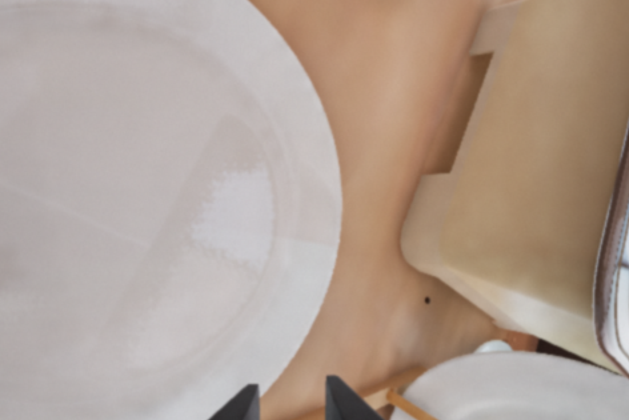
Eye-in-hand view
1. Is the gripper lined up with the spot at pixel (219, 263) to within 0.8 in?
no
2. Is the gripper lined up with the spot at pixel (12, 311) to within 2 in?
no
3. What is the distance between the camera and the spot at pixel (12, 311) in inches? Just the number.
5.9
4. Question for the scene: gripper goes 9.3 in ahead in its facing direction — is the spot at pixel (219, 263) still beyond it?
no
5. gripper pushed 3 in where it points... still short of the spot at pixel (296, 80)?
yes
